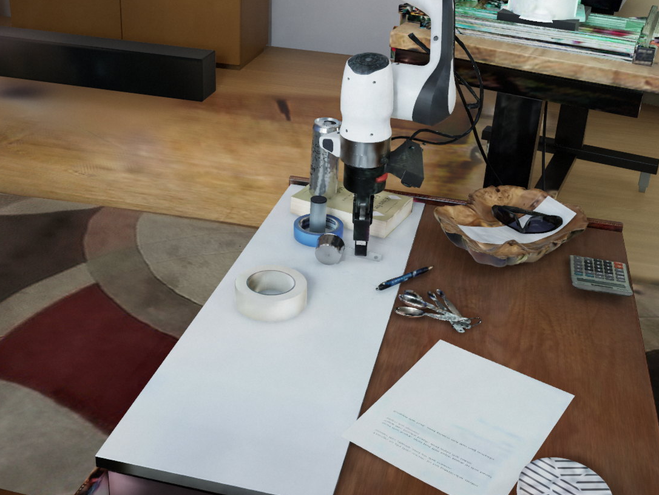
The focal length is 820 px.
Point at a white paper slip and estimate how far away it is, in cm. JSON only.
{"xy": [491, 235], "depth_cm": 156.0}
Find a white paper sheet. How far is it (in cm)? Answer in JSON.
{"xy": [479, 413], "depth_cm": 112.3}
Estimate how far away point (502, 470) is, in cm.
102.6
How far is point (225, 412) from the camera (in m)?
1.093
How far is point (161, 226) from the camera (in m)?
2.424
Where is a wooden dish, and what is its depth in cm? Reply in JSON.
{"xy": [477, 217], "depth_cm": 160.4}
